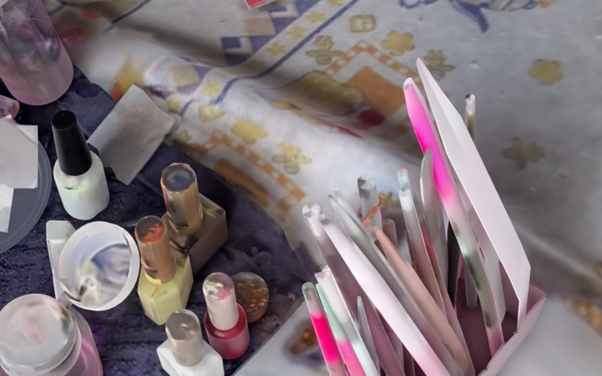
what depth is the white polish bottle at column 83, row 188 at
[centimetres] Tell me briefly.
Roughly 61.4 cm from the viewpoint.
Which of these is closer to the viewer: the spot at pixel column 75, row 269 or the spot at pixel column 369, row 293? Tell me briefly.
Looks like the spot at pixel column 369, row 293.
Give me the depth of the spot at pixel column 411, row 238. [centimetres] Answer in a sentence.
I'd estimate 49.5 cm.
